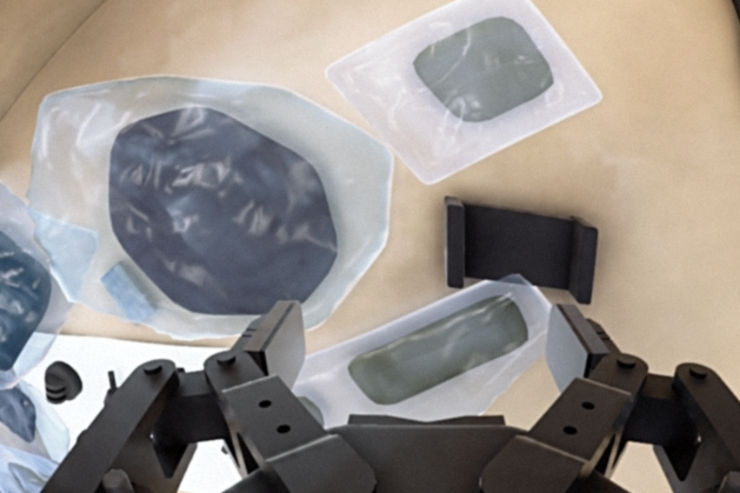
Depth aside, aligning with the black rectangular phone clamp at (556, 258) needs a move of 0.06 metres right and 0.01 metres up.
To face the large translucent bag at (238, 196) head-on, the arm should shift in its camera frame up.
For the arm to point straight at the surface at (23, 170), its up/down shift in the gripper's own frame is 0.07 metres up.
